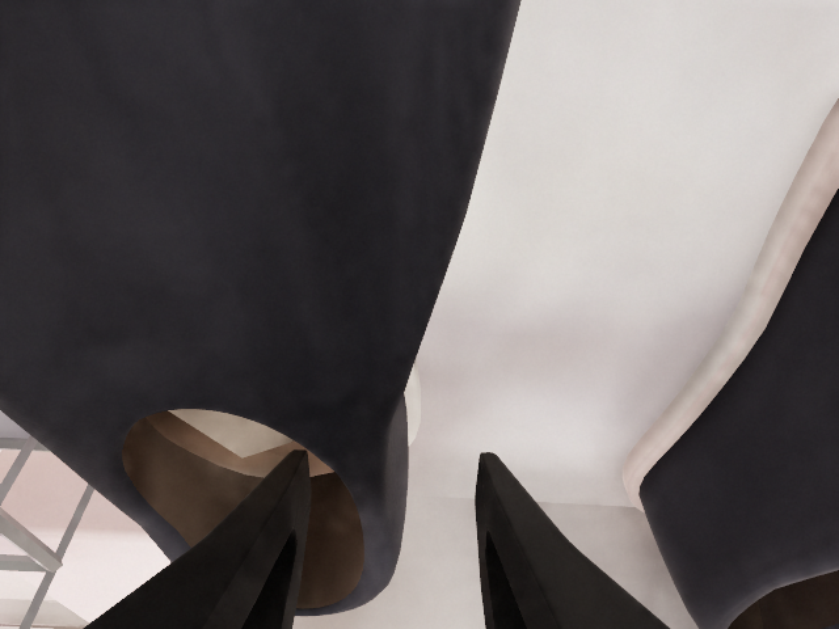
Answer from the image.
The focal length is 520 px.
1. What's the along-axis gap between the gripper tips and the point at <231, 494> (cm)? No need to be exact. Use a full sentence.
The forward distance from the fingertips along the gripper's pointing direction to the point at <231, 494> is 3 centimeters.
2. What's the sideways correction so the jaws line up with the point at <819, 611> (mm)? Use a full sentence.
The lateral move that lines the hand up with the point at <819, 611> is 136 millimeters right.
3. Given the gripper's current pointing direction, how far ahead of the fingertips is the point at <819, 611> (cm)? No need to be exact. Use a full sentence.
The forward offset of the point at <819, 611> from the gripper's fingertips along the tool axis is 2 centimeters.
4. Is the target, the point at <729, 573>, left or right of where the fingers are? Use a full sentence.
Compared with the jaws, the point at <729, 573> is off to the right.
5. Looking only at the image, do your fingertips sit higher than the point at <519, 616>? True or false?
True.
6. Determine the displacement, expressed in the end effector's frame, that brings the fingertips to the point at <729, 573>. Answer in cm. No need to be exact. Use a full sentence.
In the end effector's frame, the offset from the fingertips to the point at <729, 573> is 9 centimeters right, 5 centimeters down and 1 centimeter forward.
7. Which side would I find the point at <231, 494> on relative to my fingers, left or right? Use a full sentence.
With respect to the fingers, the point at <231, 494> is located on the left.
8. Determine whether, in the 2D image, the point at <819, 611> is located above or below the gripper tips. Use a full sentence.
In the 2D image, the point at <819, 611> is below the gripper tips.
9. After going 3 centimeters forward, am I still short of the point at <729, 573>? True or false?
False.
